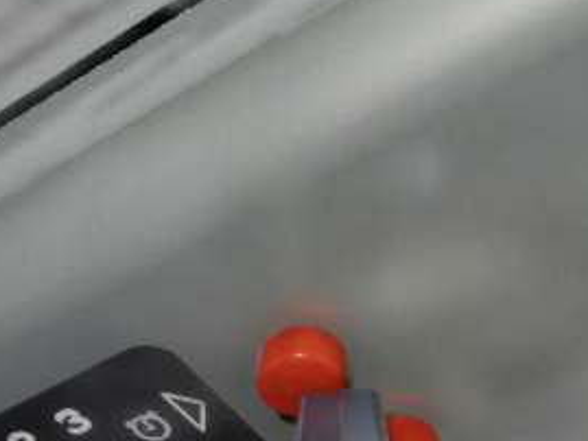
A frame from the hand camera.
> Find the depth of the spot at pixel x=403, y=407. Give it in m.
0.168m
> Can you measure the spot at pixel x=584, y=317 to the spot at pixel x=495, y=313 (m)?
0.014m
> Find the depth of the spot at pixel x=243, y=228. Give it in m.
0.146m
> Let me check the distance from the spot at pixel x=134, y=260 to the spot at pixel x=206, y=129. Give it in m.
0.024m
